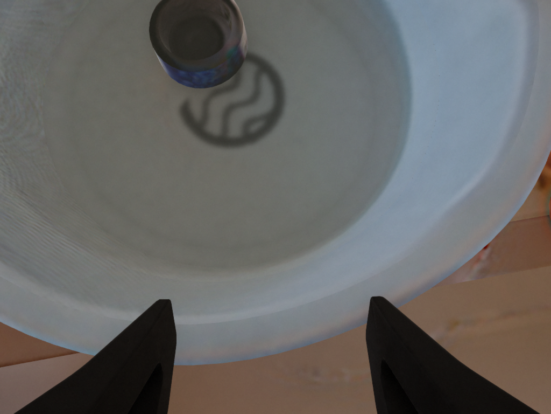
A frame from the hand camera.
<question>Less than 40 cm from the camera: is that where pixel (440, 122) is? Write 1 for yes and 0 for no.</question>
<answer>1</answer>
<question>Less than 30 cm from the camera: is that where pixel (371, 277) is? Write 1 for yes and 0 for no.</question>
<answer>1</answer>
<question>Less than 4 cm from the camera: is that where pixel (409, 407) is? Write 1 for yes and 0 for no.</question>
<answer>0</answer>
